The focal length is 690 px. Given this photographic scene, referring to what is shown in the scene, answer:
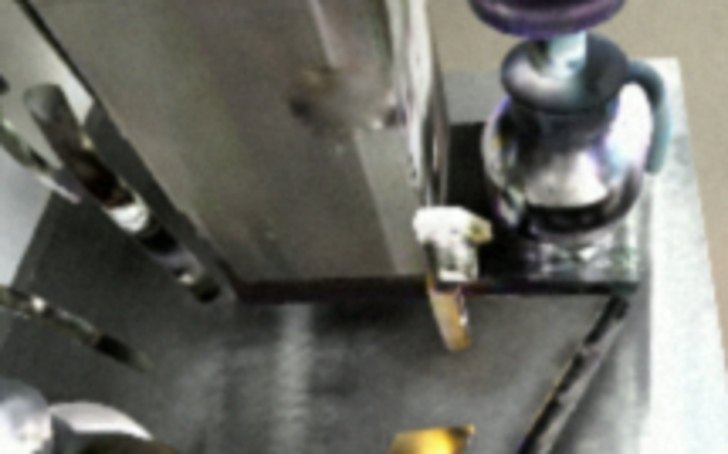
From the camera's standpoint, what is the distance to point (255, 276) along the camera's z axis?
2.384 ft

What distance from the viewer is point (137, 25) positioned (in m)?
0.52

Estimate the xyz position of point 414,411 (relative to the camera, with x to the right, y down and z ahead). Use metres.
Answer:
(0.050, 0.176, 0.637)

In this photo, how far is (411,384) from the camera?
657mm

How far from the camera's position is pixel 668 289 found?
0.66 m

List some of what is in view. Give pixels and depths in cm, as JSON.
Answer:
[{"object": "long thin strip", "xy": [590, 354], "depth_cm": 60.5}]

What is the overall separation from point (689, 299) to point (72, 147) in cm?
54.9

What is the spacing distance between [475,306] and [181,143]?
0.31 m

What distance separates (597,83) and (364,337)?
329mm

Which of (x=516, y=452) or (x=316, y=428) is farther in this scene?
(x=316, y=428)

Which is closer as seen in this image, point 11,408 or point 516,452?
point 11,408

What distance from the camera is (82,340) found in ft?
1.84

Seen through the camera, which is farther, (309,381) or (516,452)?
(309,381)

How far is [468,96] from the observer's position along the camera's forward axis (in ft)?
2.98

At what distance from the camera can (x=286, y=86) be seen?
1.762 feet

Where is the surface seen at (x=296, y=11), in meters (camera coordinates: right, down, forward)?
(-0.038, -0.133, 0.490)

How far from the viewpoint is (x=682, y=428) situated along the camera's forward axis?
560mm

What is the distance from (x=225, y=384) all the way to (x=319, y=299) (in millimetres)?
127
